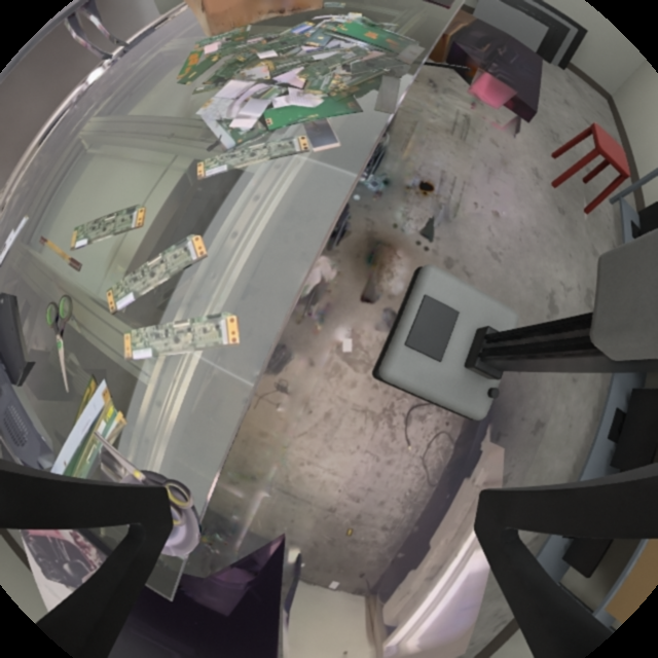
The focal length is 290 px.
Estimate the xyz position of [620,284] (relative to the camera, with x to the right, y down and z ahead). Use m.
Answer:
(0.418, -0.064, 0.256)

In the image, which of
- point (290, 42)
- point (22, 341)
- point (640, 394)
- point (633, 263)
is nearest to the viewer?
point (633, 263)

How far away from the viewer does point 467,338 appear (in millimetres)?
971

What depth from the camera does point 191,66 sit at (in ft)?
1.19

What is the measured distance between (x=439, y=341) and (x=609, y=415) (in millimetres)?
1246

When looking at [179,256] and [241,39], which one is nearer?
[179,256]

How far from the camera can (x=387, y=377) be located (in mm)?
968

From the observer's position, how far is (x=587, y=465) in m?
0.97

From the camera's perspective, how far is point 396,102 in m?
0.34

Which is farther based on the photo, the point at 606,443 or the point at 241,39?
the point at 606,443

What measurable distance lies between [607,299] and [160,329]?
2.001 ft

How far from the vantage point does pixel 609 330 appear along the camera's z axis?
0.26 m

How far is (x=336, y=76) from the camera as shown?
346mm

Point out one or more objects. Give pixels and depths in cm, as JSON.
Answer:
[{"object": "green board", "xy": [242, 155], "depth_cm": 33.0}]

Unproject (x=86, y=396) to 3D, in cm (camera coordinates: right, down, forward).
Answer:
(-33.6, 9.3, 29.1)

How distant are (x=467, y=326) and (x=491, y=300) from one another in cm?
15.9

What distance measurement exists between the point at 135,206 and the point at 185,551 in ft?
1.57

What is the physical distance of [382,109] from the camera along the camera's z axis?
1.116 ft
